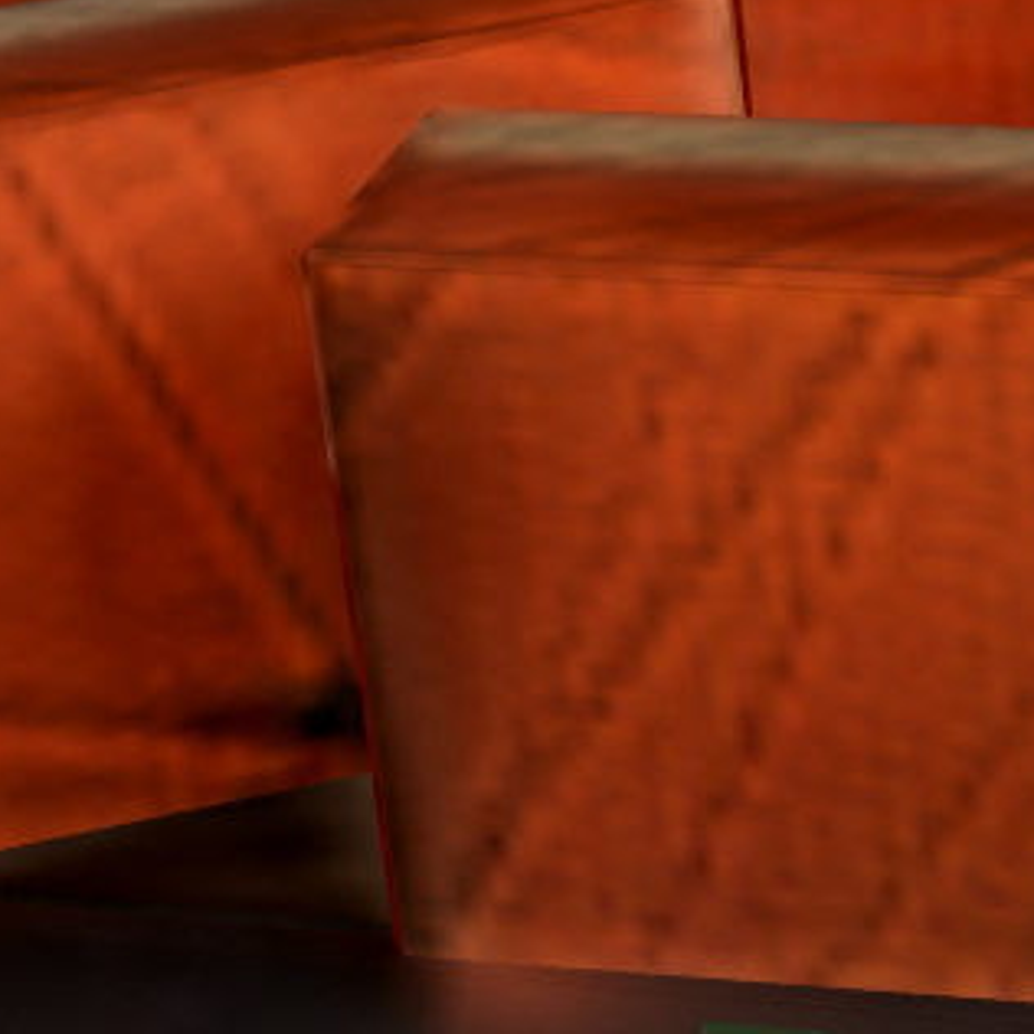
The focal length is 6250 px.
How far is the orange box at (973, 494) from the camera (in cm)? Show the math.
Actual span ≈ 8.0 cm
Edge pixels: (954, 994), (988, 124)
Span in pixels = √((988 − 954)² + (994 − 124)²) = 871 px
Depth = focal length × actual span ÷ span in pixels = 6250 × 8.0 ÷ 871 = 57.4 cm
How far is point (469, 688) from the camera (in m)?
0.575
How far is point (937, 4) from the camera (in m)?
0.615
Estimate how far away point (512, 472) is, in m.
0.563
